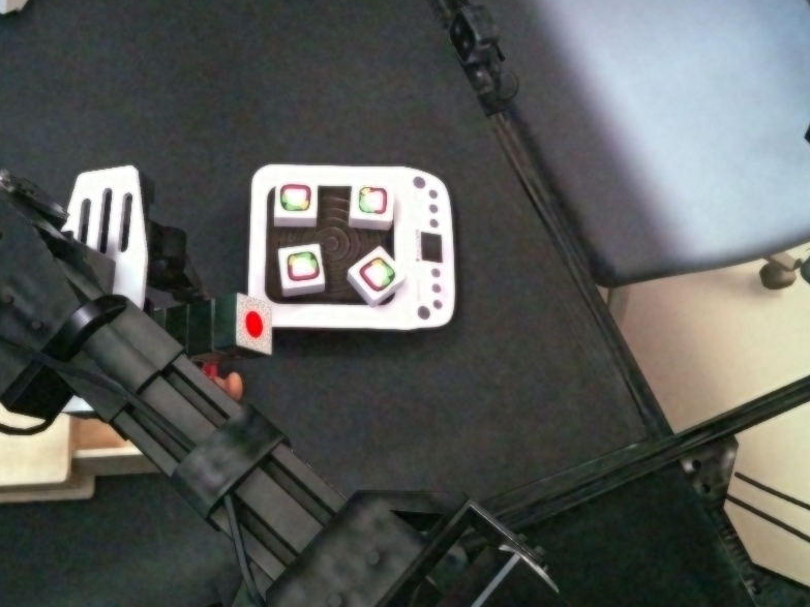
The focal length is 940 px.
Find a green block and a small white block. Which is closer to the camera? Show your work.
Green block: at (242, 323), depth: about 62.8 cm
Small white block: at (378, 215), depth: about 82.0 cm
Compare the depths: 62.8 < 82.0
Closer: green block
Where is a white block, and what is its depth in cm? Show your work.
Pixel: (293, 261)
Endpoints: (298, 246), (304, 293)
Span in pixels = sqrt((304 - 298)^2 + (293 - 246)^2) = 47 px
Physical span: about 4.1 cm
Distance = focal length * physical span / span in pixels = 940 * 4.1 / 47 = 82.0 cm
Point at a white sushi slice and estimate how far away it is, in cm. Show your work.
Pixel: (372, 270)
Endpoints: (358, 292), (394, 261)
Span in pixels = sqrt((394 - 358)^2 + (292 - 261)^2) = 48 px
Physical span: about 4.1 cm
Distance = focal length * physical span / span in pixels = 940 * 4.1 / 48 = 80.3 cm
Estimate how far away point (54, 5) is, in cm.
94.3
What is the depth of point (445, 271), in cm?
83.6
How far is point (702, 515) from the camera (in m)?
0.800
